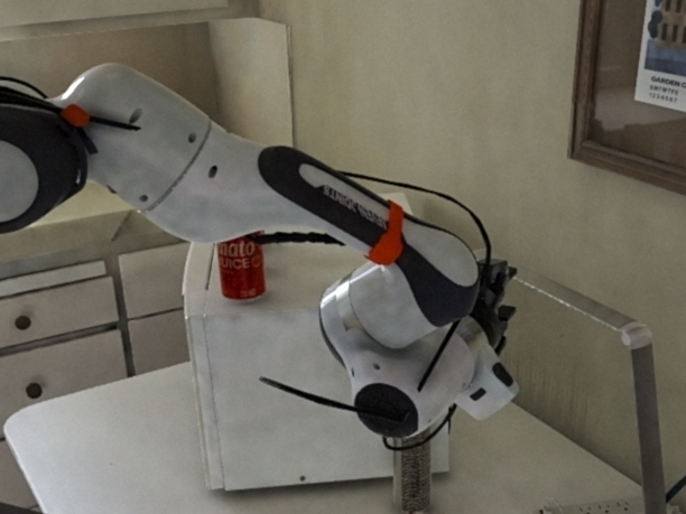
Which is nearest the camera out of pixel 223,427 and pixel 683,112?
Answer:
pixel 683,112
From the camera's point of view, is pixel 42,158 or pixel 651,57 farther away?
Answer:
pixel 651,57
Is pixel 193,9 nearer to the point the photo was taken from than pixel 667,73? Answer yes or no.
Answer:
no
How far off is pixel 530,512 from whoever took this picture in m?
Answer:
1.38
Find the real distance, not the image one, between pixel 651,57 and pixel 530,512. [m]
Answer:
0.65
